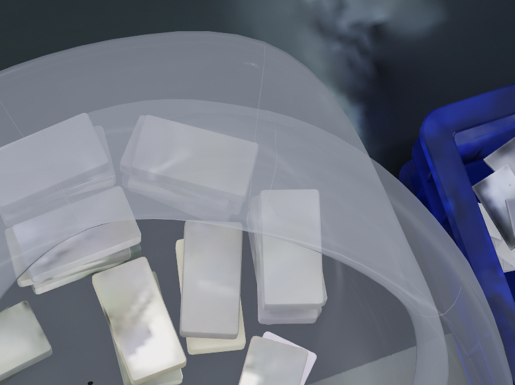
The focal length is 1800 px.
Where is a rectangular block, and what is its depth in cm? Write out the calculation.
Pixel: (207, 265)
Endpoints: (182, 279), (240, 281)
Apparent span = √((240 − 182)² + (281 − 279)²) = 58 px
Actual span ≈ 2.9 cm
Depth = focal length × actual span / apparent span = 1800 × 2.9 / 58 = 90.0 cm
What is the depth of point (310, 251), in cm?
87.9
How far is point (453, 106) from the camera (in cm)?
86.1
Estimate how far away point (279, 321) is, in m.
0.90
